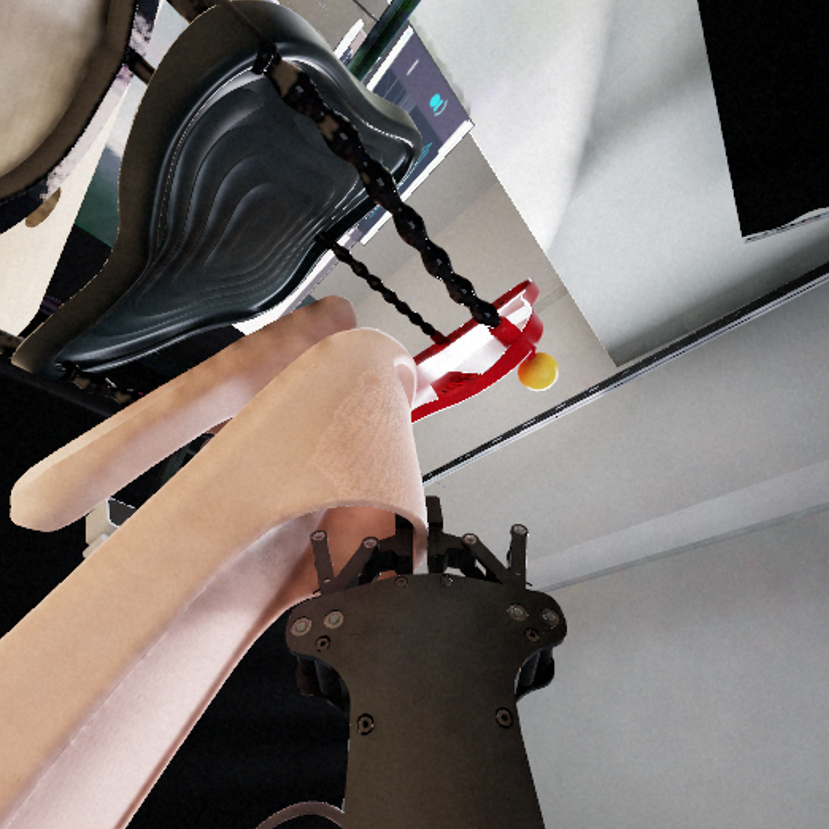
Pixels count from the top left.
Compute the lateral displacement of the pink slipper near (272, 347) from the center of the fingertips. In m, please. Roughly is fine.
left 0.09 m

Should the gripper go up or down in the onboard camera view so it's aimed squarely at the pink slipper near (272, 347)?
up

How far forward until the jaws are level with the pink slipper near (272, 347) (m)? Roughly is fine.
around 0.10 m

